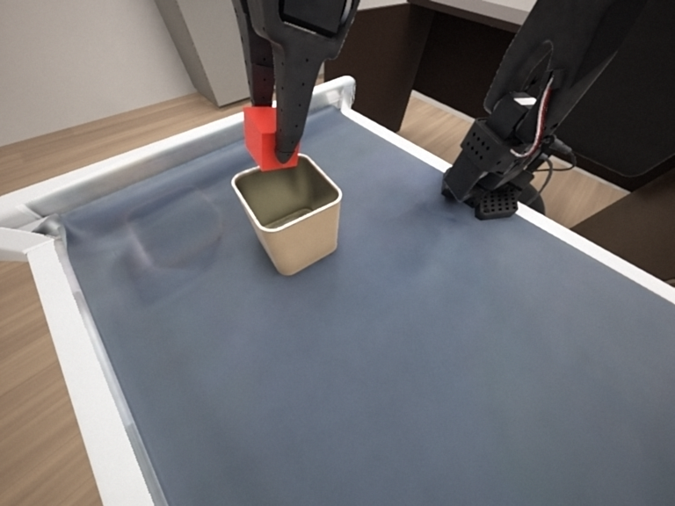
more distant of pixel (28,357) / pixel (642,169)	Pixel (28,357).
distant one of pixel (35,369), pixel (280,224)	Pixel (35,369).
deeper of pixel (369,350) and the beige container located at (304,198)	The beige container located at (304,198).
camera depth of pixel (403,301)	20.8 cm.
pixel (290,2) camera distance	8.2 cm.
